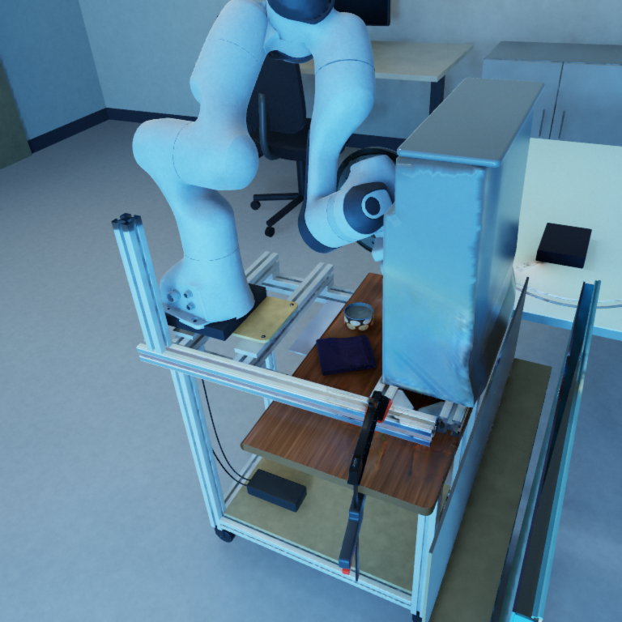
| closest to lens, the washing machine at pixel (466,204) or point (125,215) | the washing machine at pixel (466,204) |
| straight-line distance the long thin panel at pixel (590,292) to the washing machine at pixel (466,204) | 41.5 cm |
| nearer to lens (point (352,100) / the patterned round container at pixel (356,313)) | point (352,100) |
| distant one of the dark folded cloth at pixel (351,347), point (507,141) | the dark folded cloth at pixel (351,347) |
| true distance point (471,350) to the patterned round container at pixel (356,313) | 38.2 cm |
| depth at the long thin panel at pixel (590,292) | 106.4 cm |
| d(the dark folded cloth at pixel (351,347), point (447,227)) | 44.1 cm |
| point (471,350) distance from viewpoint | 93.7 cm |
